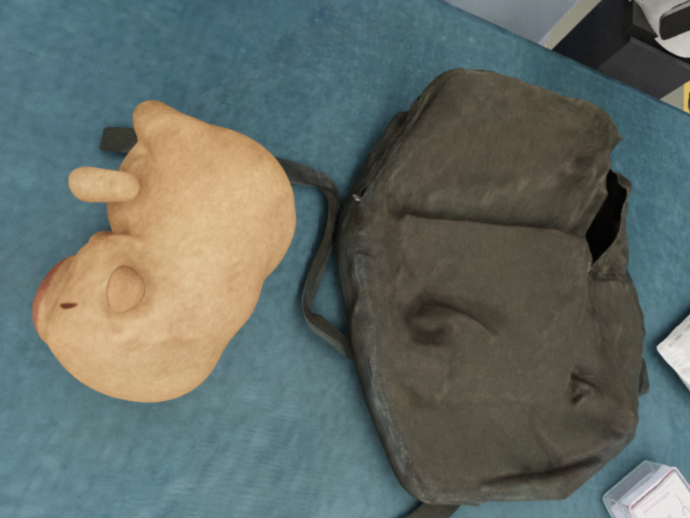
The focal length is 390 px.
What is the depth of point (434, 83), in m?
0.366
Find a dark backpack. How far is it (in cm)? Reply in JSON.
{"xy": [546, 350], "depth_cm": 40.9}
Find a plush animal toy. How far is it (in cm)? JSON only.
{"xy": [187, 185], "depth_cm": 25.2}
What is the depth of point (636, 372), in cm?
43.9
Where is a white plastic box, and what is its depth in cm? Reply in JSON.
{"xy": [640, 510], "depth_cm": 41.4}
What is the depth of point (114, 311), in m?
0.203
